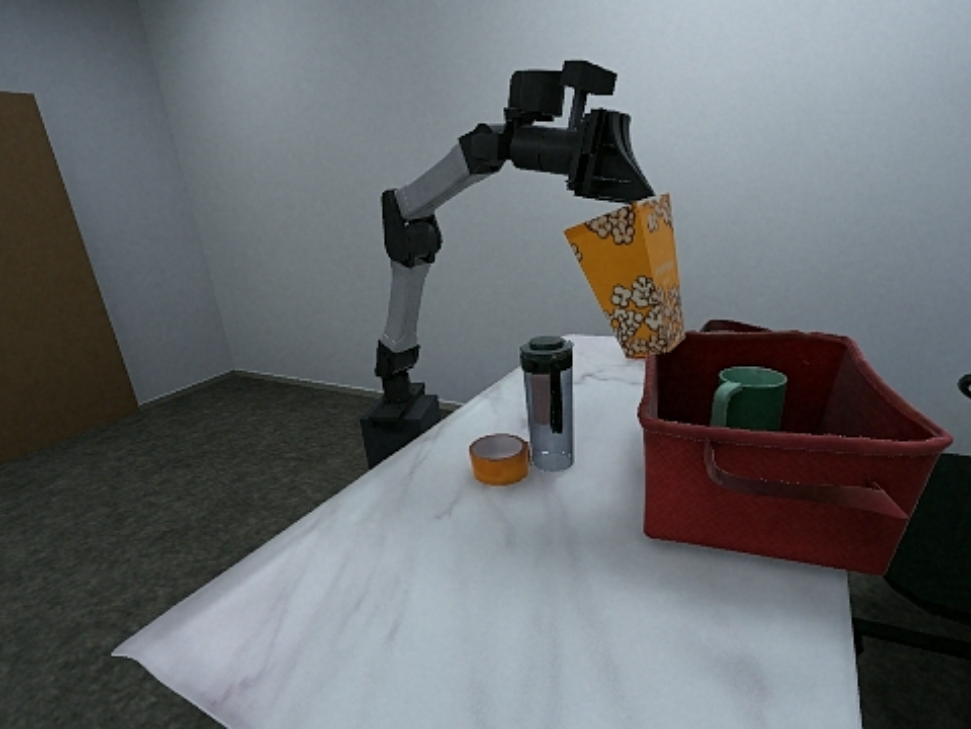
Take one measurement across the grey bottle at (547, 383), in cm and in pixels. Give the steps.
Real size ≈ 21.5 cm
Opposite edges: (547, 336), (547, 471)
Apparent size = 471 - 336 = 135 px
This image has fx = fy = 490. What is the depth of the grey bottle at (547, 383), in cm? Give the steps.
Distance = focal length × real size / apparent size = 490 × 21.5 / 135 = 78.0 cm
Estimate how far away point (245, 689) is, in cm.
48.2
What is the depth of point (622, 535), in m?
0.624
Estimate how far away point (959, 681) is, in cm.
110.2
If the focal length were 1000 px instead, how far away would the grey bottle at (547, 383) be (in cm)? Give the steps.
Distance = focal length × real size / apparent size = 1000 × 21.5 / 135 = 159.3 cm
